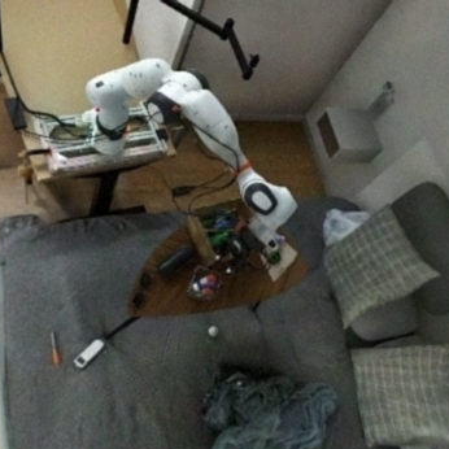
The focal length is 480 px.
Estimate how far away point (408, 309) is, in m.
2.466
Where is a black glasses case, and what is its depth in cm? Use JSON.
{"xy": [165, 270], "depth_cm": 167.9}
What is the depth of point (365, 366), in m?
2.241
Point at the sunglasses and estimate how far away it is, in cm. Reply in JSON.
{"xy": [143, 282], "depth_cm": 164.7}
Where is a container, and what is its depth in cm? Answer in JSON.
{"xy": [201, 299], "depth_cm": 172.5}
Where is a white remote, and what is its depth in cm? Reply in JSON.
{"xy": [97, 348], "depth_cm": 197.5}
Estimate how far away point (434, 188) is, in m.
2.272
